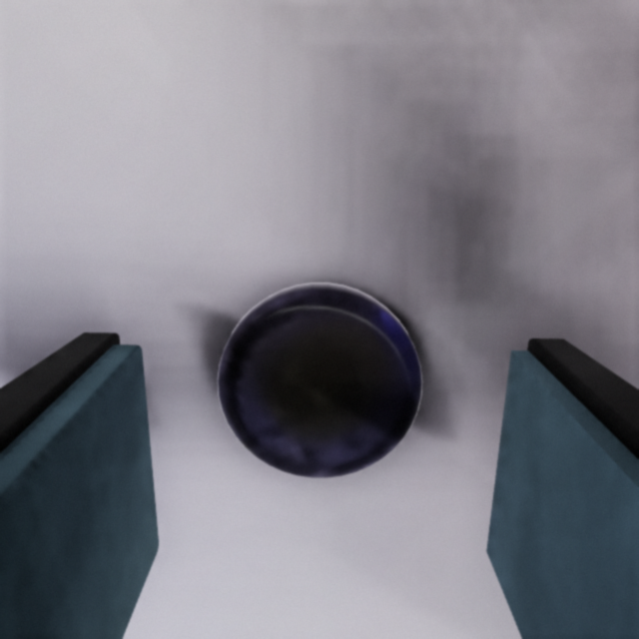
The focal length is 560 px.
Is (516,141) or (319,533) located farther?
(319,533)

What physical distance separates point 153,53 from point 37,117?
0.02 metres

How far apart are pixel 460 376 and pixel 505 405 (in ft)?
0.09

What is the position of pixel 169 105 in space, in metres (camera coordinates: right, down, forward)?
(-0.022, -0.031, 0.082)

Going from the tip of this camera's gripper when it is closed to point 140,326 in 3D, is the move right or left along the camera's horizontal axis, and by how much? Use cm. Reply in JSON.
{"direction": "left", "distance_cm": 3.0}

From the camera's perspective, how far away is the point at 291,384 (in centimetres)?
8.5

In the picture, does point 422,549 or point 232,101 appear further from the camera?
point 422,549

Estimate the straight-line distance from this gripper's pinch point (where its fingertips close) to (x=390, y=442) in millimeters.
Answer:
22

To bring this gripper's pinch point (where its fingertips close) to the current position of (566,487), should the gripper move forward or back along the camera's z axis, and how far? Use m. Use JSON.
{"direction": "back", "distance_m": 0.019}

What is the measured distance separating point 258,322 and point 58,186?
0.123 feet

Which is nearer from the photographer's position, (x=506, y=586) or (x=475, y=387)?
(x=506, y=586)

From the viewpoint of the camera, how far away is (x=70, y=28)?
7.9cm

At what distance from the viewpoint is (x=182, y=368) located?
94 millimetres

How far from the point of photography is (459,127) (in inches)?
3.25

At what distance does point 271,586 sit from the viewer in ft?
0.35

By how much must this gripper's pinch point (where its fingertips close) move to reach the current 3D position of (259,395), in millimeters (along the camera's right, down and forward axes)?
(-10, -5, 16)

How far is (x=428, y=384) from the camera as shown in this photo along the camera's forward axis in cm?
9.4

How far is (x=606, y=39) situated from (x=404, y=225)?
0.04 meters

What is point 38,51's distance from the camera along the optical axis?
8.0 cm

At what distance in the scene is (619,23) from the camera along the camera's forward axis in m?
0.08

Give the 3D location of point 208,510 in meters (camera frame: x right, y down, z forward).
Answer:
(-0.020, 0.035, 0.102)

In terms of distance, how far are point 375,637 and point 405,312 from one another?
0.07 meters

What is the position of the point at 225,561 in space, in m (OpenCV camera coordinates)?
(-0.018, 0.046, 0.105)

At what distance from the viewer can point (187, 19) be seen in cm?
7.9

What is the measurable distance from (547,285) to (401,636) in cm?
7.4
